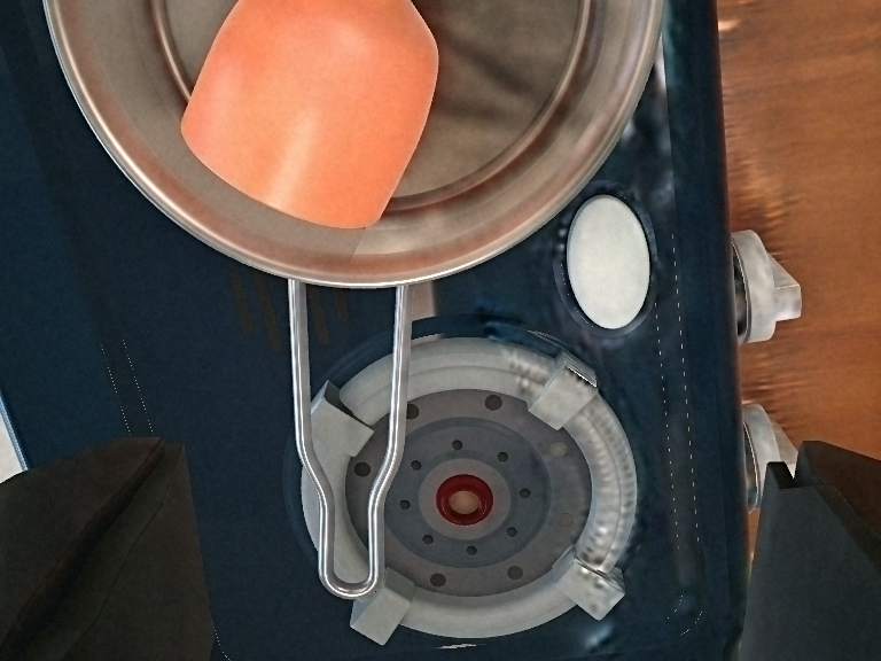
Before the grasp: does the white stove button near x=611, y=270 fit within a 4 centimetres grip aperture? yes
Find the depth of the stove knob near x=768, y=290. about 20.1 centimetres
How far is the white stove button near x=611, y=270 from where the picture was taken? about 18.7 centimetres
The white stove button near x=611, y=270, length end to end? about 2.9 centimetres
